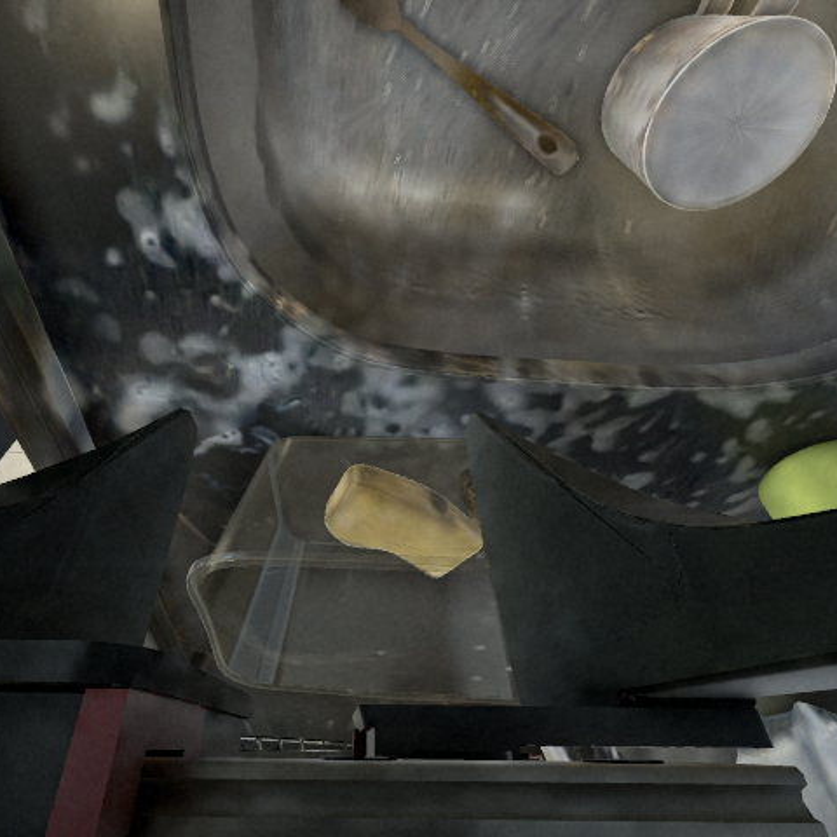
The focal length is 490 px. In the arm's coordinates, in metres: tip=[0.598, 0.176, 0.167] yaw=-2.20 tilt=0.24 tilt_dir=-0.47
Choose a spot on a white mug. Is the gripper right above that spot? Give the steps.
White mug: pixel (731, 96)
Going straight down, the gripper lands at: (359, 165)
Gap right in the image ≈ 0.178 m
Gap up in the image ≈ 0.056 m
Image right, in the arm's axes = (cos(yaw), sin(yaw)) = (cos(-2.20), sin(-2.20)) = (-0.589, -0.808)
Image up, in the arm's axes = (-sin(yaw), cos(yaw)) = (0.808, -0.589)
Move = gap right × image right + gap up × image up = 0.178 × (-0.589, -0.808) + 0.056 × (0.808, -0.589) = (-0.060, -0.177) m
Target = tip + move = (0.598, 0.176) + (-0.060, -0.177) = (0.538, -0.001) m
Distance to move = √((-0.060)² + (-0.177)²) = 0.187 m
Lined up (within 0.02 m)? 0.187 ≥ 0.02, so no
